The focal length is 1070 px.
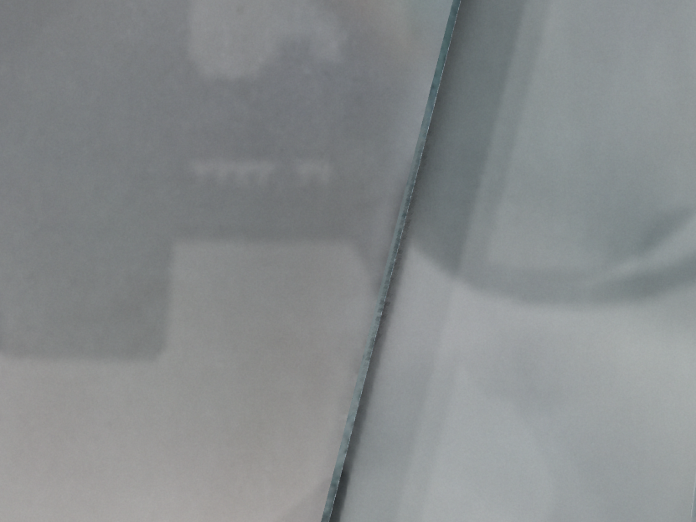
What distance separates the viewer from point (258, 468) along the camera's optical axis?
0.175m

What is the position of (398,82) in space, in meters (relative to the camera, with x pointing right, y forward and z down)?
(0.008, 0.175, -0.029)

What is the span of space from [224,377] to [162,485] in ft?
0.067

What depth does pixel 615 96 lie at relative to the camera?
7.66 inches

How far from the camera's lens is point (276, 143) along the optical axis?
0.578ft

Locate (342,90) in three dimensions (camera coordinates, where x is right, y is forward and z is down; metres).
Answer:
(-0.001, 0.176, -0.028)

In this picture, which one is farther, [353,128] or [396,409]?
[396,409]

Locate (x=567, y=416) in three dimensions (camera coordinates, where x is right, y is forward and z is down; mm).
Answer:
(40, 194, 28)

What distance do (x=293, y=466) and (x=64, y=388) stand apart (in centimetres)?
4.0

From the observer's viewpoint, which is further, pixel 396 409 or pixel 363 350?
pixel 396 409

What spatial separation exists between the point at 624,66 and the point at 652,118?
1.1cm

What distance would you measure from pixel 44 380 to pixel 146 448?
0.020 metres

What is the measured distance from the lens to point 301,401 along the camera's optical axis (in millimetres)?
175

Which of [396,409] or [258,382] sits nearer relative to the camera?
[258,382]

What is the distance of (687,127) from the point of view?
0.193 meters

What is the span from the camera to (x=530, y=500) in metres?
0.194

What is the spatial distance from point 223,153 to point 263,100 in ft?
0.036

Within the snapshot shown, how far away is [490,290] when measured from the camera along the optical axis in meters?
0.195

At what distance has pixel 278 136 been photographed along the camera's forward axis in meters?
0.176

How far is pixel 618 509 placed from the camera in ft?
0.633

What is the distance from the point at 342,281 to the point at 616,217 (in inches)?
2.15
